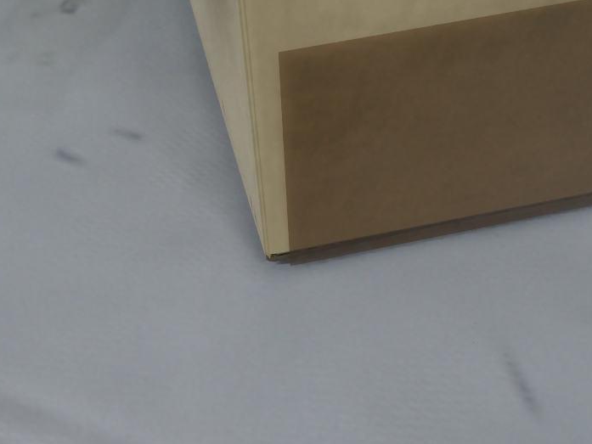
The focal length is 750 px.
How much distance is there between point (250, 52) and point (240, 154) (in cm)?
6.4

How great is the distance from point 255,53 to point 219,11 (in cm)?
3.5

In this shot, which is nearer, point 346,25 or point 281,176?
point 346,25

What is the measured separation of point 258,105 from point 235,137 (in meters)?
0.055

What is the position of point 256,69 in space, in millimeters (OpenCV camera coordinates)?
(-8, -31, 154)

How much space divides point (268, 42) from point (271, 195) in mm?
48

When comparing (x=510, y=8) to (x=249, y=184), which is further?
(x=249, y=184)

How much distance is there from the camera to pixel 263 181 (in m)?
0.182

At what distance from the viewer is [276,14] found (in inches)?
5.66

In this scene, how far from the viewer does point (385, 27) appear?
0.152 meters

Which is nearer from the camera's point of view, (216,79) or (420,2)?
(420,2)

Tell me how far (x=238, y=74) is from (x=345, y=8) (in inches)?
1.35

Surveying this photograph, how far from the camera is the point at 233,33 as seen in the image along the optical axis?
0.530 ft

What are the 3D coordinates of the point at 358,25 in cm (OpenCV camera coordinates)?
(1.3, -3.9, 15.0)

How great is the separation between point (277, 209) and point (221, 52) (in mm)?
45

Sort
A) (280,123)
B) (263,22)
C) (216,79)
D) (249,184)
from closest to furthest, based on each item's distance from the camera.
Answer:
(263,22), (280,123), (249,184), (216,79)

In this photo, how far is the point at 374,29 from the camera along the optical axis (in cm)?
15.1

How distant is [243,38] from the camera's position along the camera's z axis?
0.487 feet

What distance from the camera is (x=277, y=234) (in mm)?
201

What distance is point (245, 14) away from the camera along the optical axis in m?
0.143

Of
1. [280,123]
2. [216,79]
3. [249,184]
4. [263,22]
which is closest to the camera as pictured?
[263,22]

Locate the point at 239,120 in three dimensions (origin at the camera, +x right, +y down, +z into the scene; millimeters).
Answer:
(-14, -26, 191)

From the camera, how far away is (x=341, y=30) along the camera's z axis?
0.492ft
